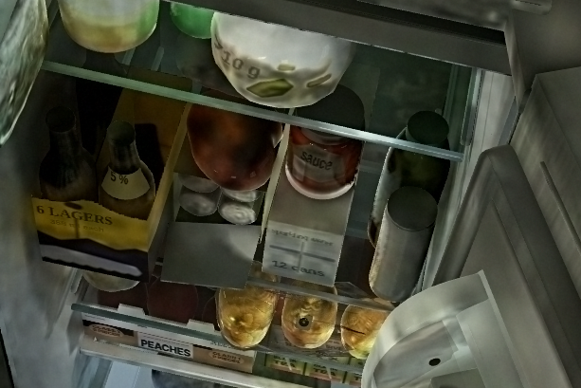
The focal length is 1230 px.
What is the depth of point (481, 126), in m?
1.09
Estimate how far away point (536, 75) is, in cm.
76.1
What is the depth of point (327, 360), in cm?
152.6
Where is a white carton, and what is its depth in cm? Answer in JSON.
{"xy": [293, 216], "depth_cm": 131.5}
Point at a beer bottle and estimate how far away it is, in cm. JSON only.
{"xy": [118, 189], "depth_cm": 124.5}
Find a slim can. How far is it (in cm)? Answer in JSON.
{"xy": [389, 272], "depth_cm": 134.2}
